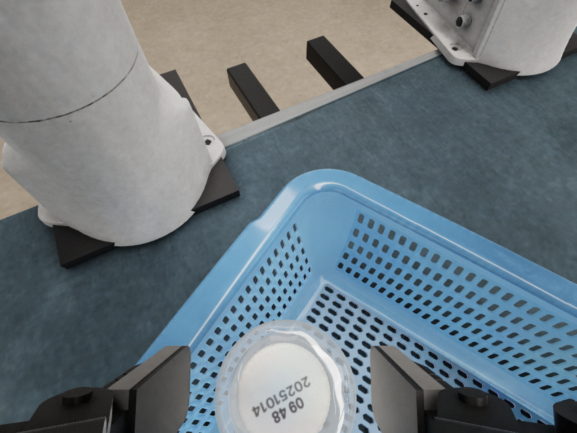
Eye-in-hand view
Input: Along the viewing direction, how far away is the blue basket at (314,203)?
Output: Around 22.3 centimeters.
Input: Along the viewing direction, how far away is the point at (562,124)?
Output: Around 37.6 centimeters.
Input: Along the viewing direction, how far away is the point at (1,115)?
Output: Around 17.9 centimeters.
Input: Along the viewing direction, how far away is the point at (374,162)?
Output: Around 35.2 centimeters.
